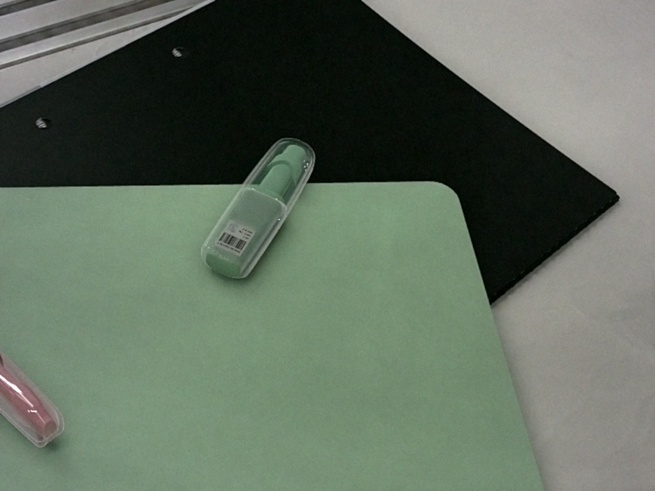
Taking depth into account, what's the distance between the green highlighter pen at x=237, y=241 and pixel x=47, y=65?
0.183 m
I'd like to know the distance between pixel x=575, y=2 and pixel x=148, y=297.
0.351 m
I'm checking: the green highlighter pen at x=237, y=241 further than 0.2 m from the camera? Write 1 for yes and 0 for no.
1
